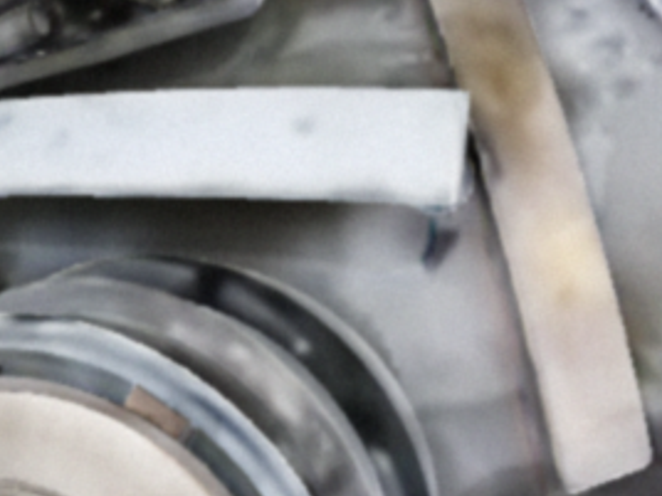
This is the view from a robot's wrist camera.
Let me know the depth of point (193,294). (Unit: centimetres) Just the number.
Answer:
21.3
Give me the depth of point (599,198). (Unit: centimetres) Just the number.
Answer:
23.7
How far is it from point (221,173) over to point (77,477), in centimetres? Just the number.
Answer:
9.8
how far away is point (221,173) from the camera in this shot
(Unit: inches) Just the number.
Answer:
7.8
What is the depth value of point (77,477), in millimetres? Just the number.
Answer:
126
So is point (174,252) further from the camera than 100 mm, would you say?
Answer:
Yes.
